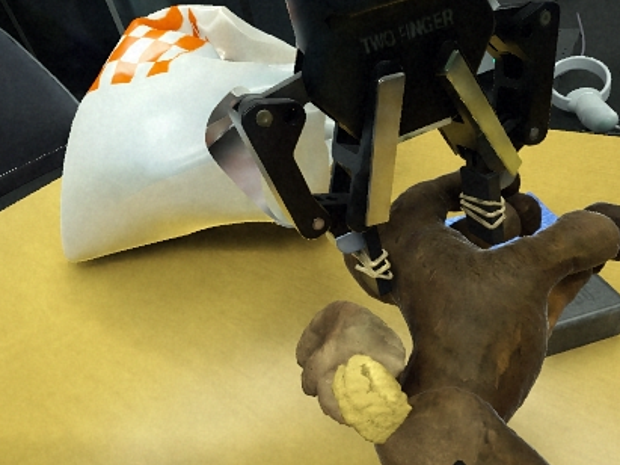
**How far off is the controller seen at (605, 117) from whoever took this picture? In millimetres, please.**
643

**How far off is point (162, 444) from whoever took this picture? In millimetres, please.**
324

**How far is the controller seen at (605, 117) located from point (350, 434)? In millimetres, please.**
588

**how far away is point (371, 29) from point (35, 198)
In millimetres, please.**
662

